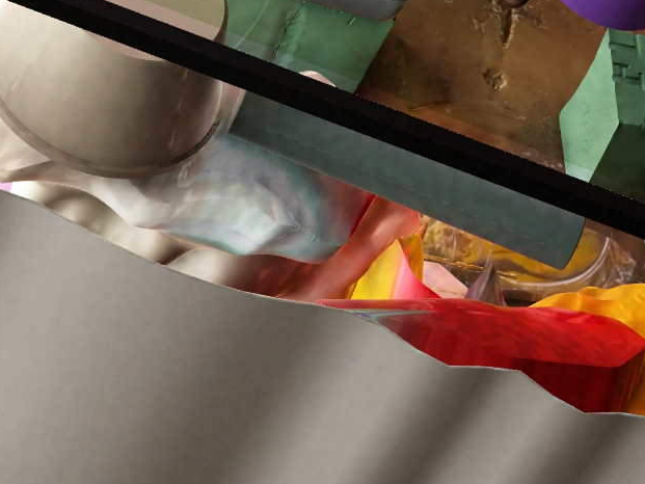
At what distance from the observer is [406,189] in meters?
1.931

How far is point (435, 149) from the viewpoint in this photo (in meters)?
1.609

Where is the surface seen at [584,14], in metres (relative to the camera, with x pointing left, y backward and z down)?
(-0.123, -1.675, -0.107)

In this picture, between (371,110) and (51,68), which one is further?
(51,68)

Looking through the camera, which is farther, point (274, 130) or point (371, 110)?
point (274, 130)

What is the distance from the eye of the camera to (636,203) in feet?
5.337

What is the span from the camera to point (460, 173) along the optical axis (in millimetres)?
1934

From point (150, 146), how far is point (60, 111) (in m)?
0.052

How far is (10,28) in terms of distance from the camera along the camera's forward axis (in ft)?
6.201

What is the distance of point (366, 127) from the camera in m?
1.606

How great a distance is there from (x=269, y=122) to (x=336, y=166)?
0.145 feet

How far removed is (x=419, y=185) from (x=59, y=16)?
38.8 cm

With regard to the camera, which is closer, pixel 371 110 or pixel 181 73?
pixel 371 110

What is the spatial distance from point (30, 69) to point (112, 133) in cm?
5.5

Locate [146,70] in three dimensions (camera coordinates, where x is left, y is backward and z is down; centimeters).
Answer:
(9.2, -185.6, -9.0)

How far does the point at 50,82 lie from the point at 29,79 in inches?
0.55

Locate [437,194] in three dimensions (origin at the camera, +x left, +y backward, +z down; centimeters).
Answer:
(-6.3, -193.1, -2.6)

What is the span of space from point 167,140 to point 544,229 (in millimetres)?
213

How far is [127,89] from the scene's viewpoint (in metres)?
1.863

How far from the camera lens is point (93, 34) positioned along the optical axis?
1852mm

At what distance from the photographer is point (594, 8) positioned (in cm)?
167.0
